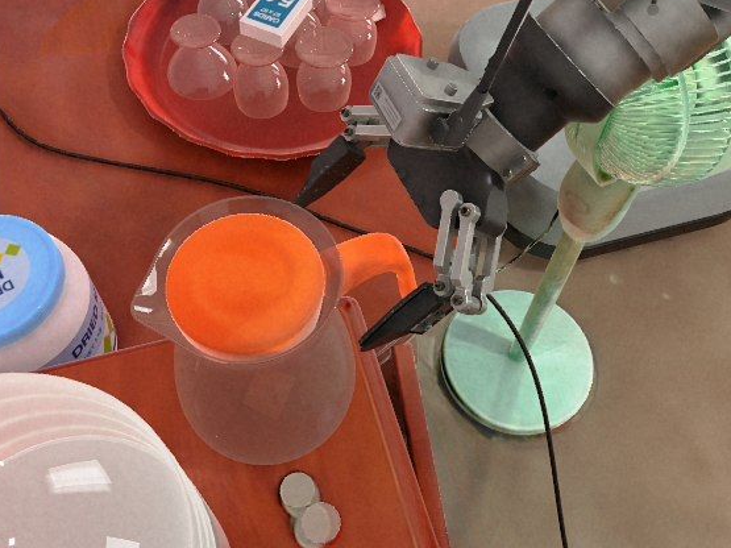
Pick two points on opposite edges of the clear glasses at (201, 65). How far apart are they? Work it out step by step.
Real span: about 10.0 cm
Opposite edges: (200, 99), (205, 14)
Span in pixels = sqrt((205 - 200)^2 + (99 - 14)^2) = 85 px
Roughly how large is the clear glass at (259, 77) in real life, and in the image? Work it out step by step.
Real span: about 9.2 cm
Opposite edges: (257, 39), (262, 118)
Span in pixels = sqrt((262 - 257)^2 + (118 - 39)^2) = 79 px
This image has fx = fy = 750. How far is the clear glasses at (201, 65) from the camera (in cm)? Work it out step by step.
Distance = focal length * real span / span in pixels = 750 * 10.0 / 85 = 88.2 cm
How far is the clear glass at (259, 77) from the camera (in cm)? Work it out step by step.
Distance = focal length * real span / span in pixels = 750 * 9.2 / 79 = 87.3 cm
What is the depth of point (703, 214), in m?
1.532
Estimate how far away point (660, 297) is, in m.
1.566
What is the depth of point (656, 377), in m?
1.470
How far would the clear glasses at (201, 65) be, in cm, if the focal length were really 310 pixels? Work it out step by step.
Distance = focal length * real span / span in pixels = 310 * 10.0 / 85 = 36.5 cm
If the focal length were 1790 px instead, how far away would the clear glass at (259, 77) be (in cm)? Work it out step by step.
Distance = focal length * real span / span in pixels = 1790 * 9.2 / 79 = 208.5 cm
